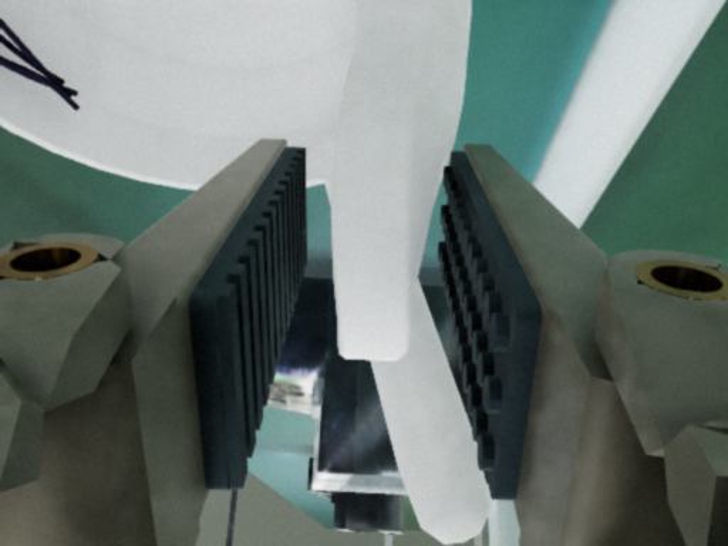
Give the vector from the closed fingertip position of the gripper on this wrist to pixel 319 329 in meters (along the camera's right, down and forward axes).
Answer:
(-0.033, 0.049, 0.355)

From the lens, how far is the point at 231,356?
53 millimetres

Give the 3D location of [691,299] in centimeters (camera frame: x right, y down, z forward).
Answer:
(1.9, 0.1, 3.7)

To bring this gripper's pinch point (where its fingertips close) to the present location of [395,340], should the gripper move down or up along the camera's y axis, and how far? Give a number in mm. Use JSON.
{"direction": "down", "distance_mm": 18}

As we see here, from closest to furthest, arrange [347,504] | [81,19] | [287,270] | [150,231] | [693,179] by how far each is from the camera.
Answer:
1. [150,231]
2. [287,270]
3. [81,19]
4. [693,179]
5. [347,504]

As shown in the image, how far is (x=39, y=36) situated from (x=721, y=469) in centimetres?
14.9

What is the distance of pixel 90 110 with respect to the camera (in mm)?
144

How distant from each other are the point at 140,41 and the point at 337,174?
0.10m

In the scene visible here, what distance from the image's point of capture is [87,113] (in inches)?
5.64

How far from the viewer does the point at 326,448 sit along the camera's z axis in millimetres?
425

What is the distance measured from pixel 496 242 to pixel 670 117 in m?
0.32

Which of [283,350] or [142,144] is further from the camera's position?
[283,350]

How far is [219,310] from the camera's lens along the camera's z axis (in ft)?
0.17

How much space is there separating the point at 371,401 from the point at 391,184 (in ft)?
1.24

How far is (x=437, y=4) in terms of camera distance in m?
0.08

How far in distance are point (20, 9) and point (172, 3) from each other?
0.03m

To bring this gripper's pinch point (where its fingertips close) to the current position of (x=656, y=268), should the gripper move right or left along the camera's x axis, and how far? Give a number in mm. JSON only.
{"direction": "right", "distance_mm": 17}

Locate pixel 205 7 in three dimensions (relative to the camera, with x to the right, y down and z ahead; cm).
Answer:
(-3.7, -6.2, 15.3)

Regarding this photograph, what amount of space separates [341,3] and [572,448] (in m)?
0.13

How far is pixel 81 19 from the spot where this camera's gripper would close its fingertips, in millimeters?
88

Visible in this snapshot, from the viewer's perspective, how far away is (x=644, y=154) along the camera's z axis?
372mm

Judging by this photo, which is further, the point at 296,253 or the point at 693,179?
the point at 693,179

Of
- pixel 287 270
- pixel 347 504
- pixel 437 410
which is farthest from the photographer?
pixel 347 504

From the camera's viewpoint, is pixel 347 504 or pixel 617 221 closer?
pixel 617 221

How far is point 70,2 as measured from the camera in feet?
0.46

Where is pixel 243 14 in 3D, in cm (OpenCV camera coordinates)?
(-2.8, -6.1, 15.4)

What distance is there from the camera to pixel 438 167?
0.09 metres
